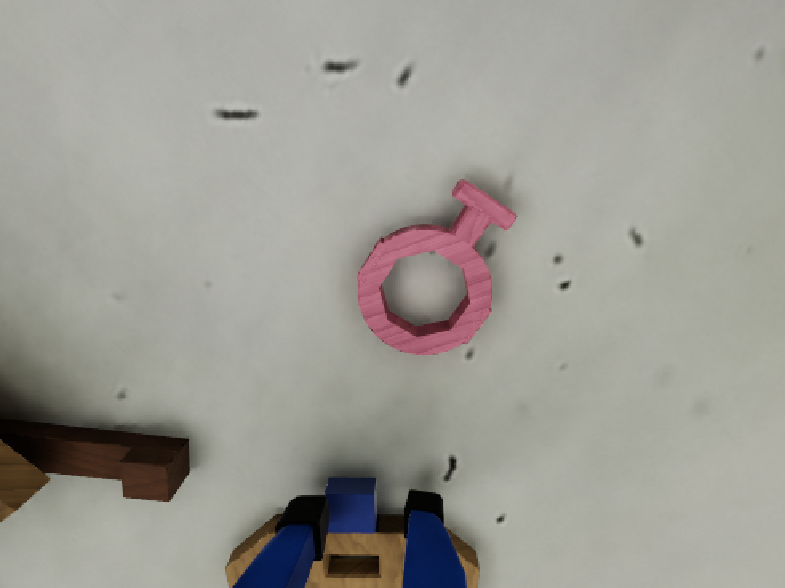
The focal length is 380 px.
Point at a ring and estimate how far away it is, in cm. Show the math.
Position in the image: (418, 237)
Edges: (388, 345), (488, 195)
Span in pixels = √((488 − 388)² + (345 − 195)²) = 180 px
Physical span ≈ 4.8 cm
Distance from the camera = focal length × physical span ÷ span in pixels = 380 × 4.8 ÷ 180 = 10.1 cm
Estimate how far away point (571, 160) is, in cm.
9.9
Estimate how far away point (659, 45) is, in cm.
9.1
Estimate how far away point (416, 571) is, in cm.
9.6
